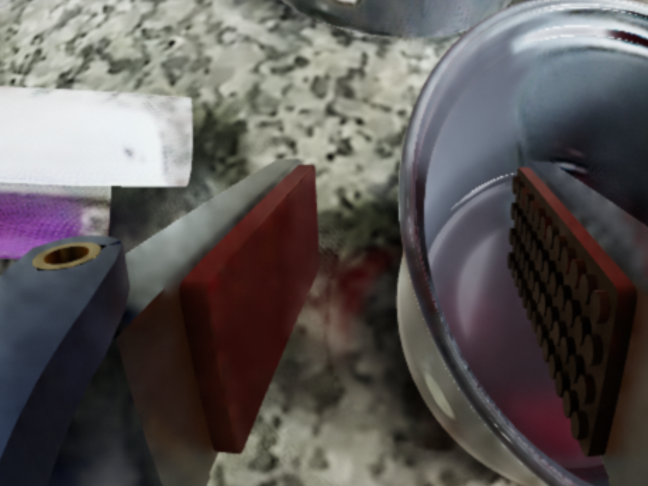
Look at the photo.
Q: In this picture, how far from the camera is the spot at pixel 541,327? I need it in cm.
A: about 6.8 centimeters
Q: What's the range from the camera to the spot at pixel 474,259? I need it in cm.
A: about 16.5 centimeters
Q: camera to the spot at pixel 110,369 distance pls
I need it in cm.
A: about 3.8 centimeters
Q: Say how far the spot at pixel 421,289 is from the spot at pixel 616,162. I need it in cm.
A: about 12.7 centimeters
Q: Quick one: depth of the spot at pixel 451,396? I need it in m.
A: about 0.106 meters
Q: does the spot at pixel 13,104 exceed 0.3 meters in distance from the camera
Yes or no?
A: no
